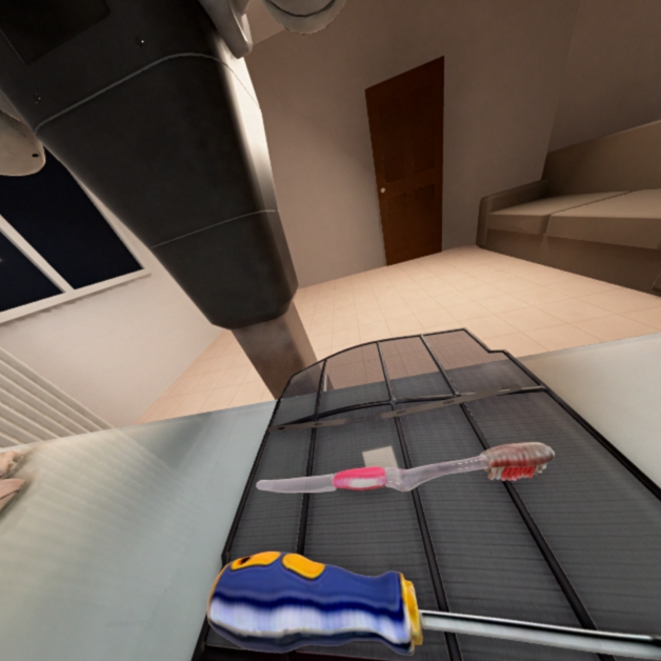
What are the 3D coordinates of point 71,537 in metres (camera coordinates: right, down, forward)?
(-0.245, 0.194, 0.179)

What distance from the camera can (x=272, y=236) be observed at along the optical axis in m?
0.266

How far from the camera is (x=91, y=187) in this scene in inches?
8.20

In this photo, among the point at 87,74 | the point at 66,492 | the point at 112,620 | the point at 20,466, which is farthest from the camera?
the point at 20,466

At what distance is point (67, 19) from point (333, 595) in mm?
412

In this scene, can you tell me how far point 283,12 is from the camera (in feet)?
0.659

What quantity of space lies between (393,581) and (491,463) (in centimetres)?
7.9

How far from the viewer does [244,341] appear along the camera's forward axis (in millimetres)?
342

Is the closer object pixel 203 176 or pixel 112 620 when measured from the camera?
pixel 112 620

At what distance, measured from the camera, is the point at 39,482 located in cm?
24.6

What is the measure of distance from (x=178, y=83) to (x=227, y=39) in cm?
7.6

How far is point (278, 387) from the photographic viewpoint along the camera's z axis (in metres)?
0.402

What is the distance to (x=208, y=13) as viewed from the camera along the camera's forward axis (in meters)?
0.167

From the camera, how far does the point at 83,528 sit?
18.3 cm

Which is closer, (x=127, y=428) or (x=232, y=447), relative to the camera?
(x=232, y=447)

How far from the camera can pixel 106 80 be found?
163 millimetres

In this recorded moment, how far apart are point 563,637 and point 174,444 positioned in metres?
0.331

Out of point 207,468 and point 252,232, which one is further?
point 252,232

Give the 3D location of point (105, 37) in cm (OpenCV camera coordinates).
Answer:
(-17.4, -22.5, 15.2)

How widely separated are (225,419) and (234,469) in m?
0.077

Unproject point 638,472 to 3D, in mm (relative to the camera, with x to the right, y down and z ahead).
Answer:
(179, 83, 116)

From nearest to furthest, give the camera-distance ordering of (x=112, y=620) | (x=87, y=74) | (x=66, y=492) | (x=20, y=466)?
1. (x=112, y=620)
2. (x=87, y=74)
3. (x=66, y=492)
4. (x=20, y=466)
